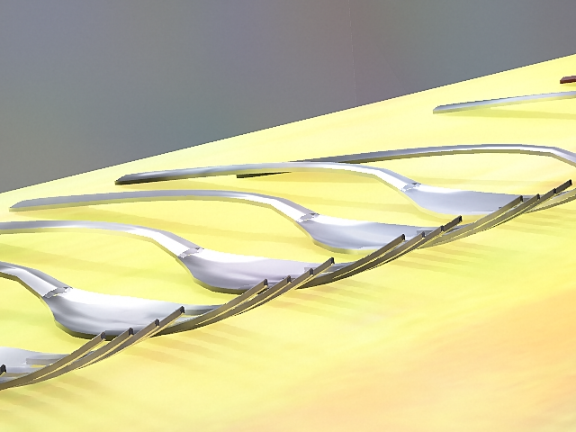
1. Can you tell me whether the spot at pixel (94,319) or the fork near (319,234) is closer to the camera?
The spot at pixel (94,319) is in front.
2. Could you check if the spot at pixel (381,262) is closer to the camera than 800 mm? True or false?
true
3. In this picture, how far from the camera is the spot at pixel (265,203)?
Its depth is about 461 mm.
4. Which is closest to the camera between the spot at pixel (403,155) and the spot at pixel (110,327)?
The spot at pixel (110,327), it seems.
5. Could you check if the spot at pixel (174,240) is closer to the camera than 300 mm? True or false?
false
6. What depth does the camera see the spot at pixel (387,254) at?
382 mm, roughly.
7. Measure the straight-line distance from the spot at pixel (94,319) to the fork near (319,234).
approx 78 mm
